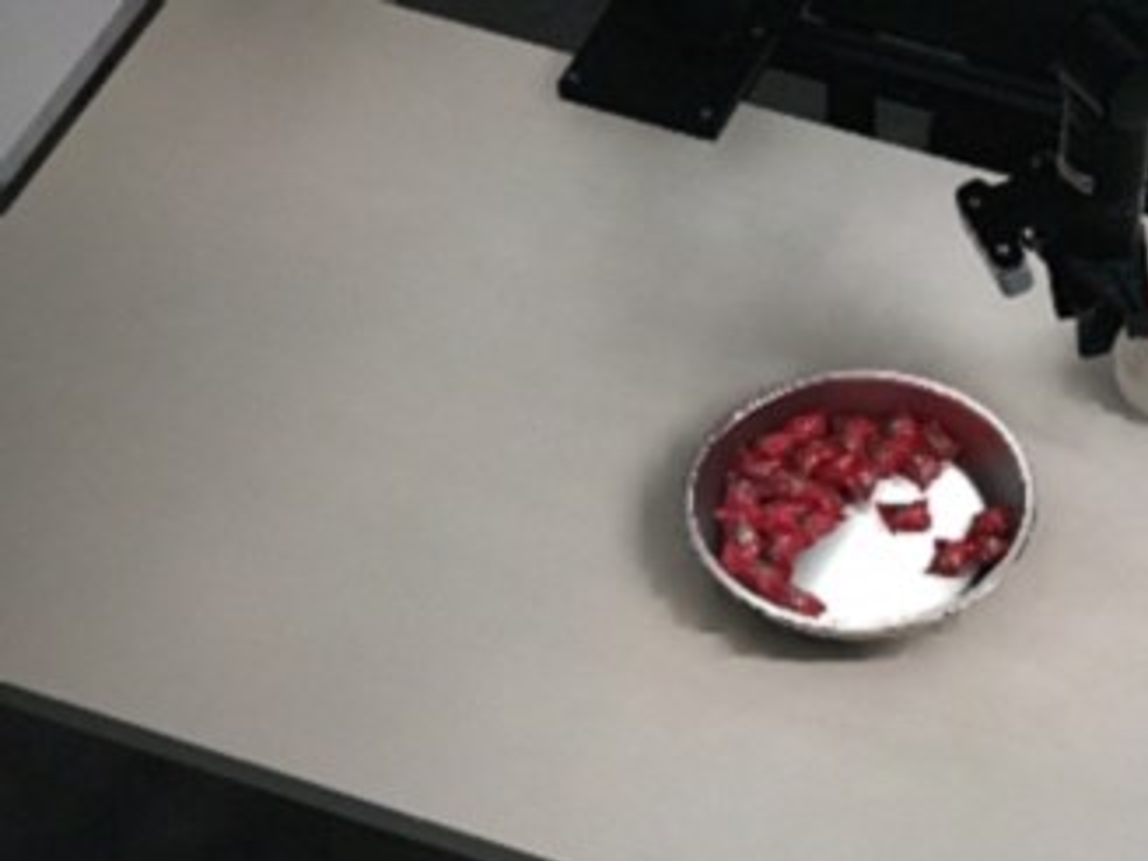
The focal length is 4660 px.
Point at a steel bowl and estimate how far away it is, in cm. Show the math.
Pixel: (873, 561)
Edge pixels: (683, 504), (1035, 504)
Size in the image = 1035 - 683 = 352 px
Physical size ~ 23.0 cm
Depth = focal length * physical size / size in the image = 4660 * 23.0 / 352 = 304.5 cm
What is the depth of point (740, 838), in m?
2.920
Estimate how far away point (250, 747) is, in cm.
296.7
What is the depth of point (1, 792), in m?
3.907
